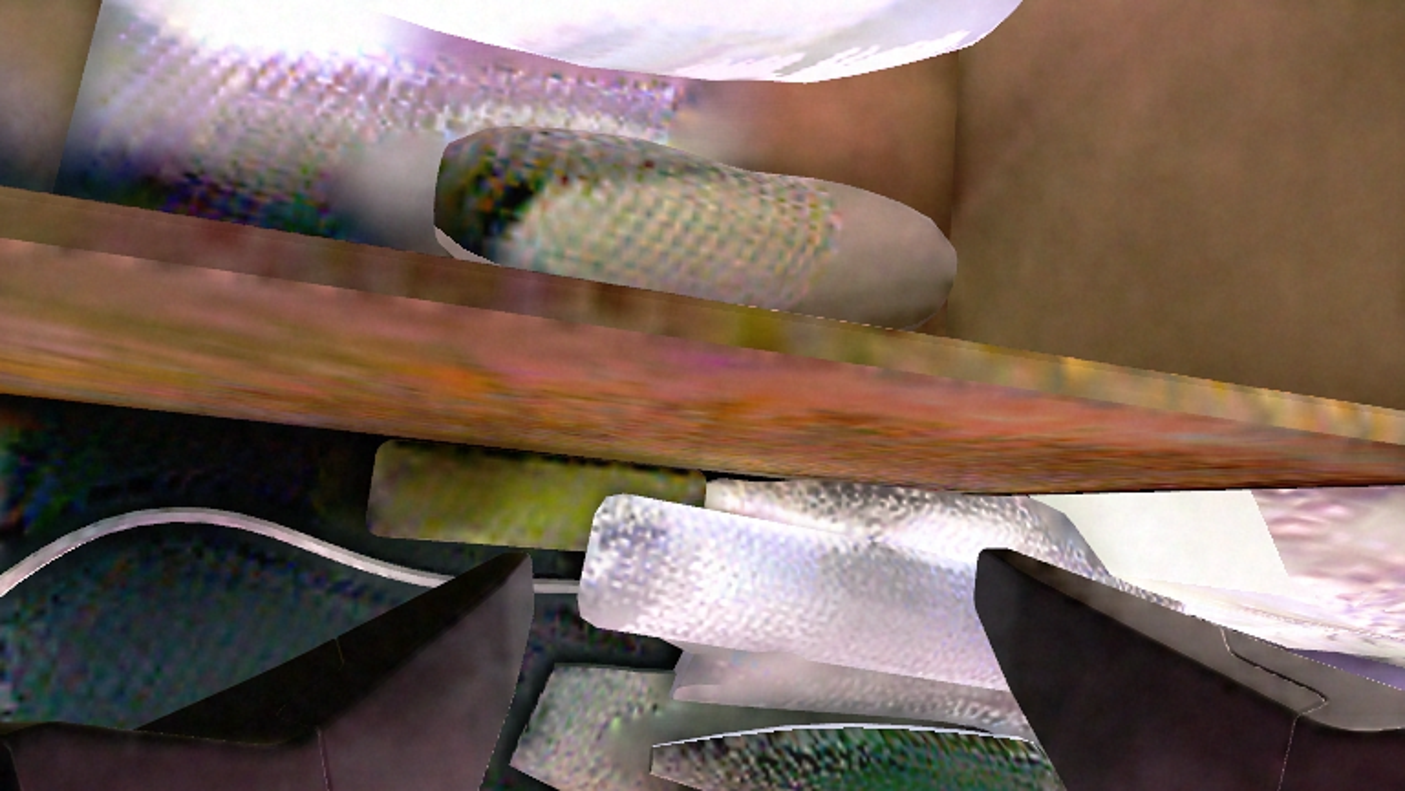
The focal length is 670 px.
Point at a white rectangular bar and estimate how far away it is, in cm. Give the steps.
Position in the image: (738, 586)
Endpoints: (791, 651), (811, 529)
Size in the image = sqrt((811 - 791)^2 + (651 - 529)^2) = 124 px
Real size ≈ 2.4 cm
Distance from the camera = focal length * real size / size in the image = 670 * 2.4 / 124 = 13.0 cm
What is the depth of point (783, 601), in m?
0.131
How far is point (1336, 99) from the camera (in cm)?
8.5
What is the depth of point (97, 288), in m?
0.040
